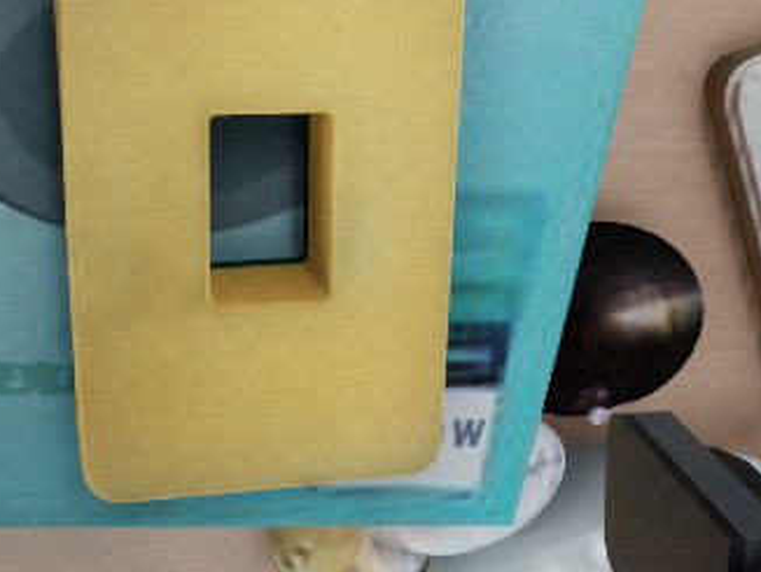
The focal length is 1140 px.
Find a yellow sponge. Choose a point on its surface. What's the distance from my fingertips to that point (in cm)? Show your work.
Where the fingertips would meet: at (276, 479), depth: about 15.2 cm
Yellow sponge: at (192, 40), depth: about 18.0 cm
Forward = object depth - fingertip depth = 18.0 - 15.2 = 2.8 cm
Right of the fingertips: about -1.4 cm
Down from the fingertips: about -6.3 cm
Total distance = sqrt(forward^2 + right^2 + down^2) = sqrt(2.8^2 + (-1.4)^2 + (-6.3)^2) = 7.0 cm
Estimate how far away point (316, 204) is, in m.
0.207
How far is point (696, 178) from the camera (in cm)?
34.0
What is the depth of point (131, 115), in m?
0.182
